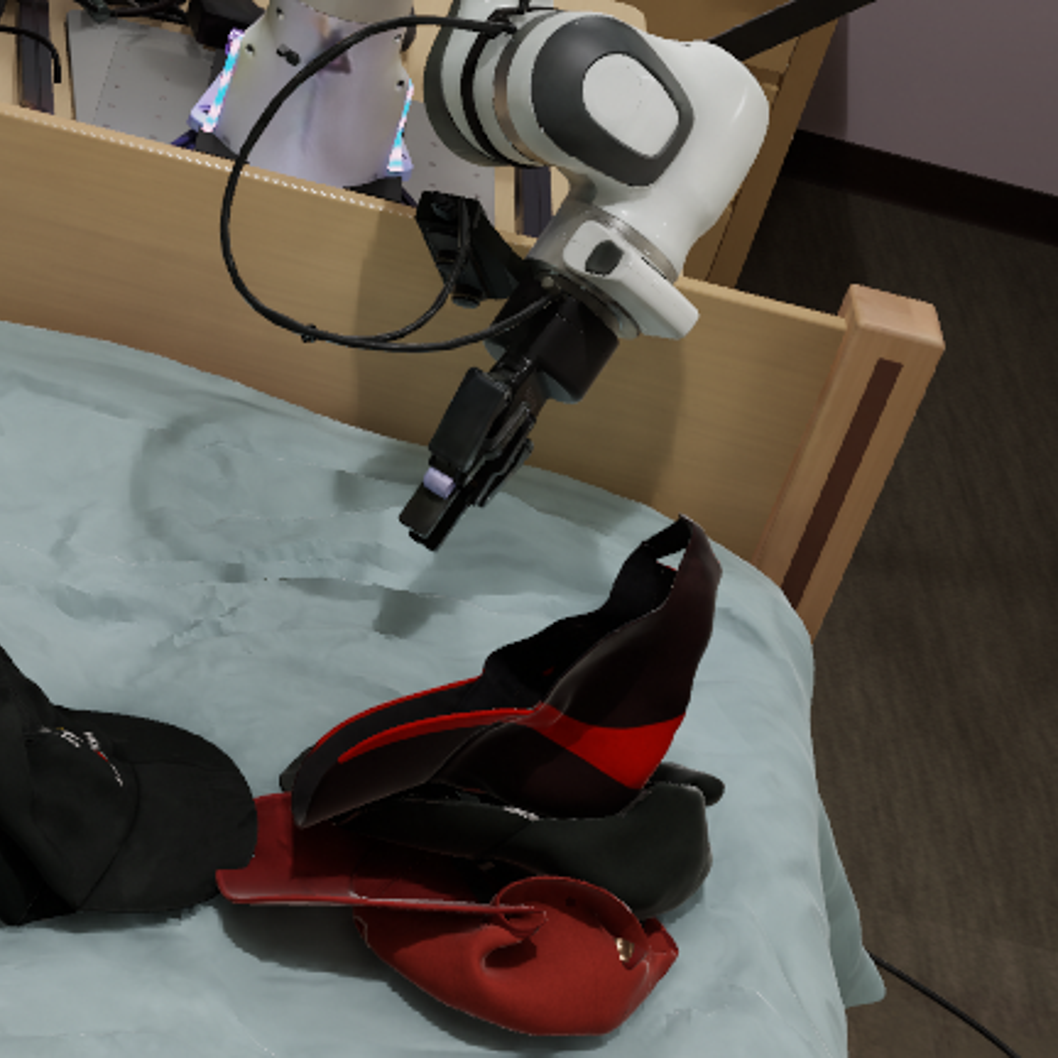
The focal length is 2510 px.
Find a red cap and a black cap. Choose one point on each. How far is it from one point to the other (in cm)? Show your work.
Red cap: at (586, 978), depth ~ 135.1 cm
Black cap: at (40, 767), depth ~ 137.7 cm
Difference in the image plane ~ 31.7 cm
Depth difference = 137.7 - 135.1 = 2.6 cm
Total distance = sqrt(difference in the image plane**2 + depth difference**2) = sqrt(31.7**2 + 2.6**2) = 31.8 cm
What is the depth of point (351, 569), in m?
1.68
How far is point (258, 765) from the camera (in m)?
1.50
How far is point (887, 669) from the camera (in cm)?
324.4
